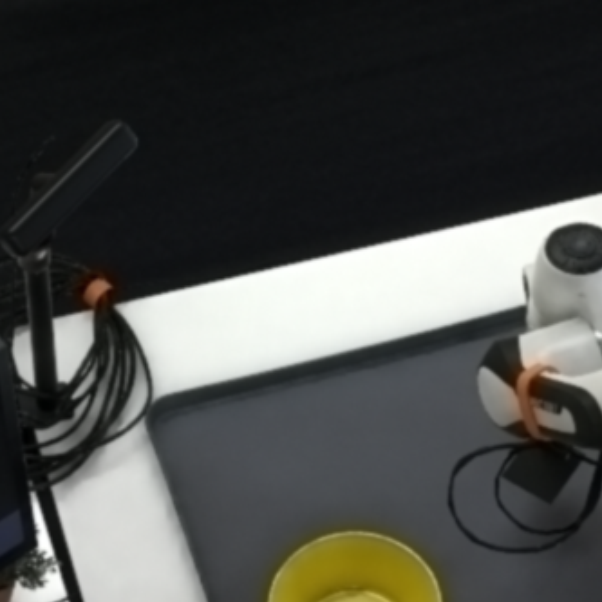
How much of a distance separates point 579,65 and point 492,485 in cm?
135.6

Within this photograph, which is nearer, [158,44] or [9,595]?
[9,595]

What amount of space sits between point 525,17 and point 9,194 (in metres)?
0.753

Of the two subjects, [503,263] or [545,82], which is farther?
[545,82]

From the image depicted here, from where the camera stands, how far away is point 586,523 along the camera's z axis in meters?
4.463

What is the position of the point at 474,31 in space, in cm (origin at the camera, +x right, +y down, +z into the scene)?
(23.7, -36.7, 576.6)

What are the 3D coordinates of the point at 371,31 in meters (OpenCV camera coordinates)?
(0.096, -0.367, 5.767)

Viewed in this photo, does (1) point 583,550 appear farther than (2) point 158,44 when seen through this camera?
No

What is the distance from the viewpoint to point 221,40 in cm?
575.9

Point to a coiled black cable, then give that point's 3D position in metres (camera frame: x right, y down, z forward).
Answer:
(118, 324), at (-0.198, 0.026, 4.599)

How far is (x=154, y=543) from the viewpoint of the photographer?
4455mm

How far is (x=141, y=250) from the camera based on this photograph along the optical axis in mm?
5565

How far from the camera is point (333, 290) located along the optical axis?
4.634m

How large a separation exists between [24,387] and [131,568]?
25.6 centimetres

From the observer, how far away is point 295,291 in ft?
15.199

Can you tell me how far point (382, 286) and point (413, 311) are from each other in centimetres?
4.7

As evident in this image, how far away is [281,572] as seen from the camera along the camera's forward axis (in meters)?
4.356

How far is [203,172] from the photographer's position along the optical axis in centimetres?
563.5
